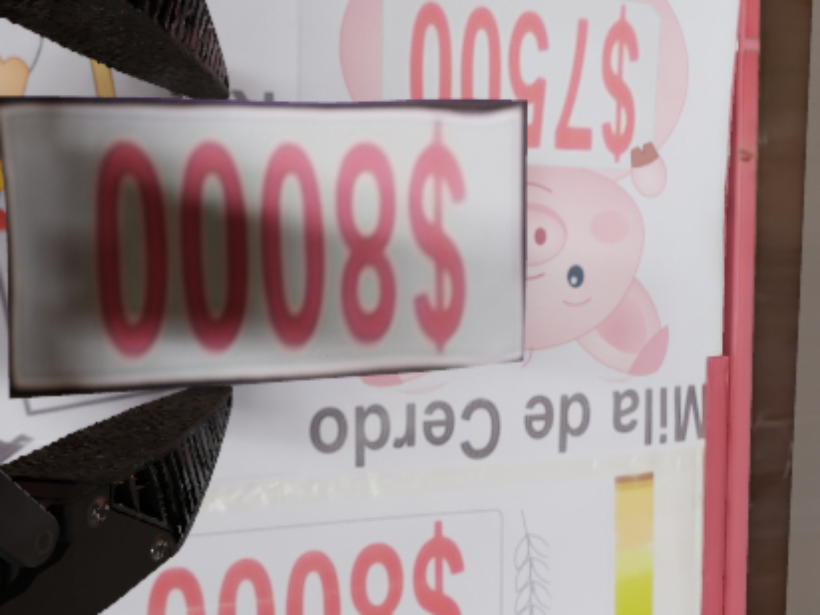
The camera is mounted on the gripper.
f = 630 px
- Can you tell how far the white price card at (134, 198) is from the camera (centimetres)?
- about 18.3 centimetres
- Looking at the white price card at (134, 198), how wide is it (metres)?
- about 0.084 metres
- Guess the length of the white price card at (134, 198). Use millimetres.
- about 152 millimetres
